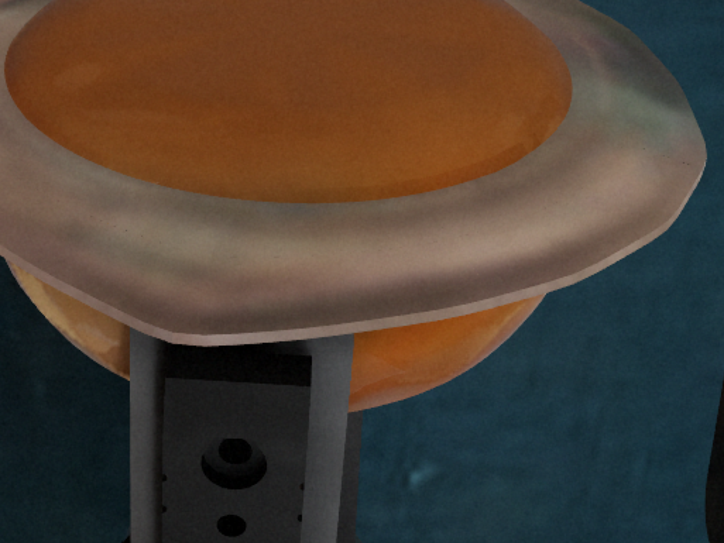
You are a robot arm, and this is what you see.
Operator: Between pixel [487, 477] and pixel [249, 185], which is at greater depth? Tell me briefly.
Robot: The farther one is pixel [487, 477].
Operator: So how far away from us is the orange rounded dome @ [78, 95] in this picture? Tell me briefly.
Robot: 0.162 m or so.
Operator: What's the camera's distance to pixel [651, 68]? Tell me briefly.
Robot: Maybe 0.189 m.
Operator: Where along the depth axis is pixel [656, 127], counting from the camera? Tell me briefly.
Robot: About 0.175 m.
